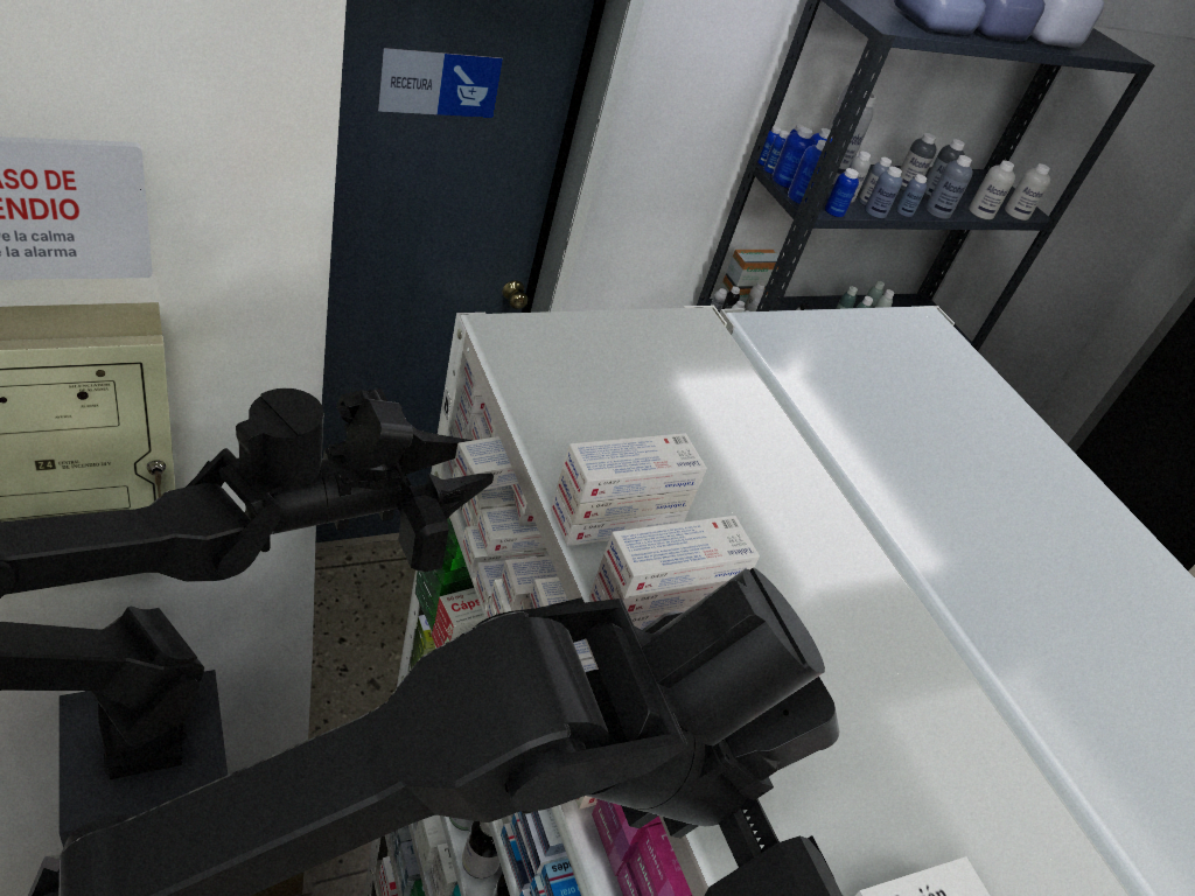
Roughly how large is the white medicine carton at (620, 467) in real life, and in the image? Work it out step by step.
Physical size ≈ 11.2 cm
Endpoints: (567, 474), (701, 459)
Size in the image = sqrt((701 - 567)^2 + (474 - 459)^2) = 135 px
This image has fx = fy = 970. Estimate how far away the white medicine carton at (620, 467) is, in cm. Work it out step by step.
Distance from the camera = focal length * physical size / size in the image = 970 * 11.2 / 135 = 80.5 cm
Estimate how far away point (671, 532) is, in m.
0.731
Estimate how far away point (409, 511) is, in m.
0.826
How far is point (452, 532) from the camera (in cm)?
110.5
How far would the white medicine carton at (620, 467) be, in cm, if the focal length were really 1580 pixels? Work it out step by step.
Distance from the camera = focal length * physical size / size in the image = 1580 * 11.2 / 135 = 131.1 cm
